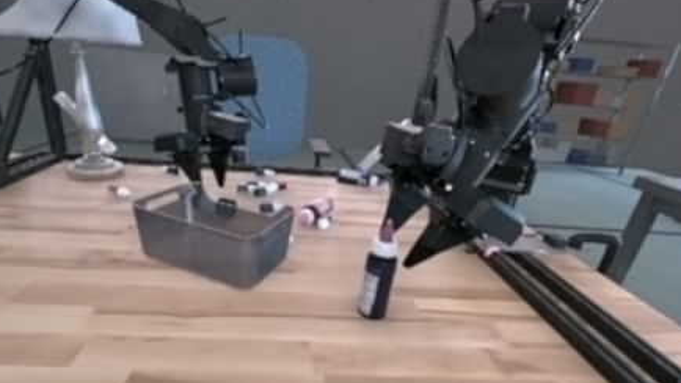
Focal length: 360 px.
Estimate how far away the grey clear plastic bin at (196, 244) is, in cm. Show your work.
True size ~ 20.7 cm
Edges: (133, 215), (286, 252)
Apparent size = sqrt((286 - 133)**2 + (252 - 215)**2) = 157 px
Distance from the camera = focal length * true size / apparent size = 360 * 20.7 / 157 = 47.5 cm
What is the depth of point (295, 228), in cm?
64.1
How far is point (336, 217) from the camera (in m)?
0.704
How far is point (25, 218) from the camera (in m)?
0.588
